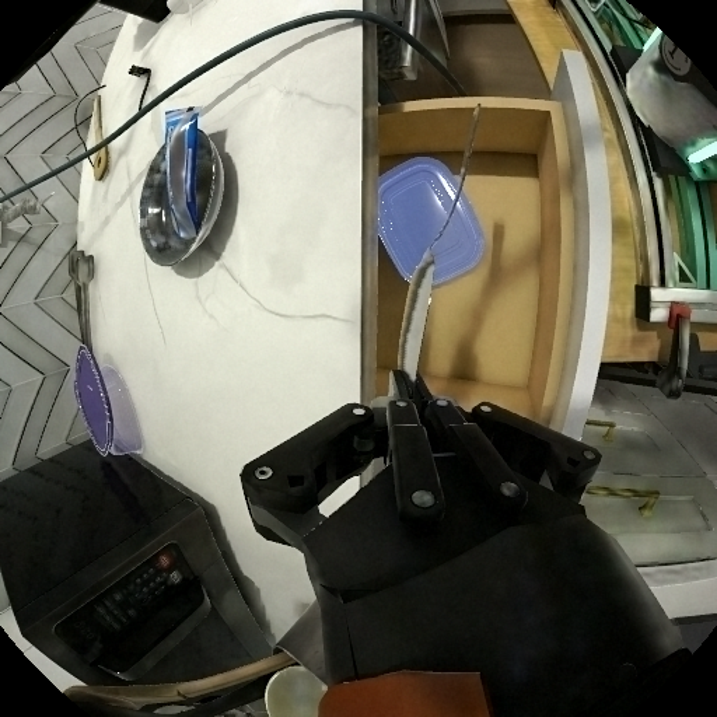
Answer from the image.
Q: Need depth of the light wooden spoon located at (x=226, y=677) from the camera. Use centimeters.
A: The camera is 11.8 centimetres from the light wooden spoon located at (x=226, y=677).
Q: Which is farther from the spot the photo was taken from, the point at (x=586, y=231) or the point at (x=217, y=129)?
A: The point at (x=217, y=129).
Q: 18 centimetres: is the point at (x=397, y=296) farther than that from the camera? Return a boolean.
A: true
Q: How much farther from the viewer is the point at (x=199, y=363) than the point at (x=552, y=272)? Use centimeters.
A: Around 4.6 centimetres, I think.
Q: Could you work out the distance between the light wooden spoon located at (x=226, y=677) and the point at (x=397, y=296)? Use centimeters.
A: Around 43.6 centimetres.
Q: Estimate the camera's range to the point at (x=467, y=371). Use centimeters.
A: 37.9 centimetres.
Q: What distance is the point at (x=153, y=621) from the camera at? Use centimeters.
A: About 22.8 centimetres from the camera.
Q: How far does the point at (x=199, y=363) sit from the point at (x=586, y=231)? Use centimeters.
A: My estimate is 36.4 centimetres.
